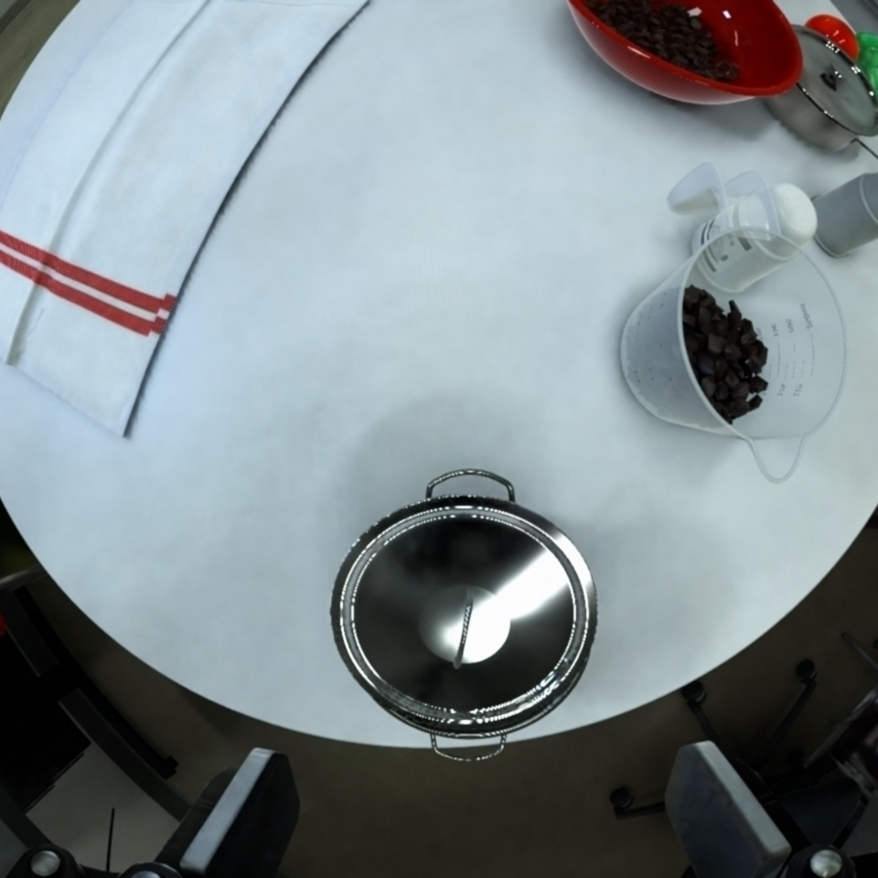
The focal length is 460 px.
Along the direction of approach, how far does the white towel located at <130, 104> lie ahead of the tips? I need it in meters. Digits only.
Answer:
0.134
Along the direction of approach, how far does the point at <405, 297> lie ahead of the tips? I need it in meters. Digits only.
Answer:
0.142
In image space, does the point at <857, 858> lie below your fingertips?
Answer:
yes
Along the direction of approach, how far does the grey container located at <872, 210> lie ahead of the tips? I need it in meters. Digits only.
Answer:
0.086
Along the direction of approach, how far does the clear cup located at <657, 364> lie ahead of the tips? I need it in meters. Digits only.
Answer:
0.083
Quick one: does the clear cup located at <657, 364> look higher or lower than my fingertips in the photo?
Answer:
higher
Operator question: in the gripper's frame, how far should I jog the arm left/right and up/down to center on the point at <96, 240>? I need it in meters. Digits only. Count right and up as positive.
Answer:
[-0.252, 0.200]
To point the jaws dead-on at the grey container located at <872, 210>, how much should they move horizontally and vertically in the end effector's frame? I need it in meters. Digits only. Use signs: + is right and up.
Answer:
[0.223, 0.198]
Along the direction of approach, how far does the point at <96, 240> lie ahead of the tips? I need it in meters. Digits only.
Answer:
0.137
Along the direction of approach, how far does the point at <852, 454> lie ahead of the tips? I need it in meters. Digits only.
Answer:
0.141
